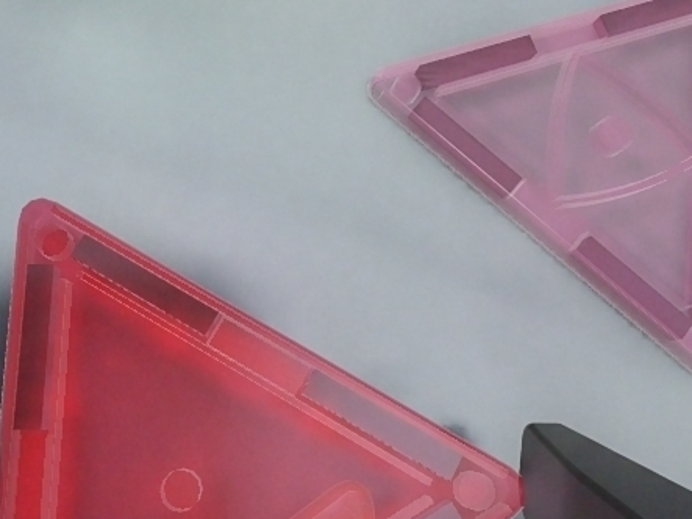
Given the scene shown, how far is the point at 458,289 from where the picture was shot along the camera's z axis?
130mm

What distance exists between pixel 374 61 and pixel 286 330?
0.05 metres

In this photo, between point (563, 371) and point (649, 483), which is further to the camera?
point (563, 371)

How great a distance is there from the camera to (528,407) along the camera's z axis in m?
0.13

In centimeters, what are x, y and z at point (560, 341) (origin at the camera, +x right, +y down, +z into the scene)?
(3.3, 1.3, 13.1)

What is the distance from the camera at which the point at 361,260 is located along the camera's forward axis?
0.13m

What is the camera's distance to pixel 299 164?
129 millimetres

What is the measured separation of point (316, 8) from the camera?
0.442 ft

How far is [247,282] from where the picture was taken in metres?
0.12

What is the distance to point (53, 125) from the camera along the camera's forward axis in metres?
0.12

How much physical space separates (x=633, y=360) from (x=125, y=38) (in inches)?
3.83

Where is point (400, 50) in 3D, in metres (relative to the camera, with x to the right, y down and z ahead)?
(0.009, -0.036, 0.136)

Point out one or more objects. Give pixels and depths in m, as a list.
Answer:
- pink triangle tile (656, 144): 0.135 m

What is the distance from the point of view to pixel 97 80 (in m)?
0.12

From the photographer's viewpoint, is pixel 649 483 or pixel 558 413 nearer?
pixel 649 483

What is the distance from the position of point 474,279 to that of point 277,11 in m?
0.06
